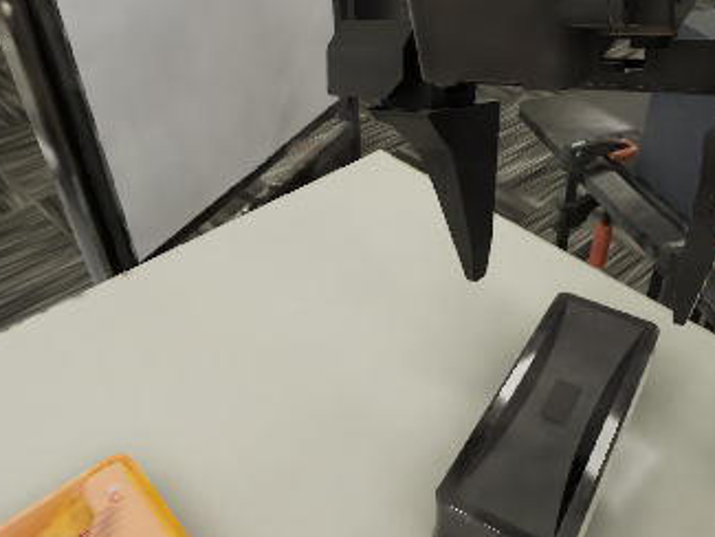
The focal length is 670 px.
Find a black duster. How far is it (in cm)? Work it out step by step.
Location: (509, 463)
Edges: (481, 418), (608, 469)
Apparent size = sqrt((608 - 481)^2 + (469 - 418)^2) = 137 px
Physical size ≈ 4.9 cm
Distance from the camera = focal length * physical size / apparent size = 670 * 4.9 / 137 = 24.0 cm
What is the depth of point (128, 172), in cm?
86.6
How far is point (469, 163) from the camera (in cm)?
26.0
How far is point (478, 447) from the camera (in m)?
0.245
